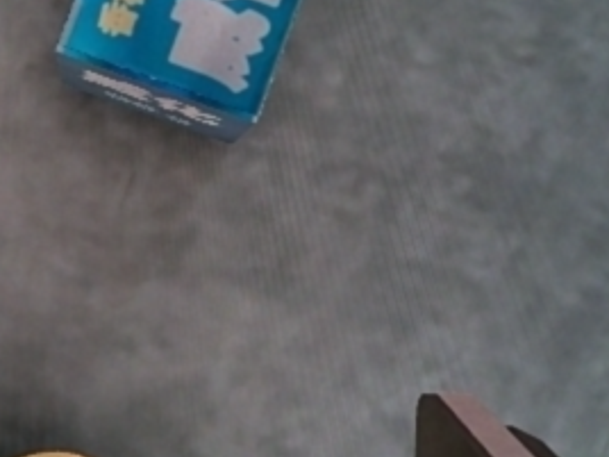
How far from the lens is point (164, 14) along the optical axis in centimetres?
23.5

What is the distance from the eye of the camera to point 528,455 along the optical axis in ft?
0.42

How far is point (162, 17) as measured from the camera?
0.772 ft

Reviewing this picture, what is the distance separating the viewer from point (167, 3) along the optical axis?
236 millimetres

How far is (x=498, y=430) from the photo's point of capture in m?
0.14

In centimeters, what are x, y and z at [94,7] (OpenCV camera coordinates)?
(-5.3, -5.6, 23.2)

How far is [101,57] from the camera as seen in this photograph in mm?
232

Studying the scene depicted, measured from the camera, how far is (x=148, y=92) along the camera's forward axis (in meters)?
0.24

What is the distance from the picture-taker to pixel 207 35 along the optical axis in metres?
0.24

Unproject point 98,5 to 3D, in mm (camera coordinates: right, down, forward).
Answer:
(-52, -57, 232)

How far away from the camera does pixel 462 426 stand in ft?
0.45
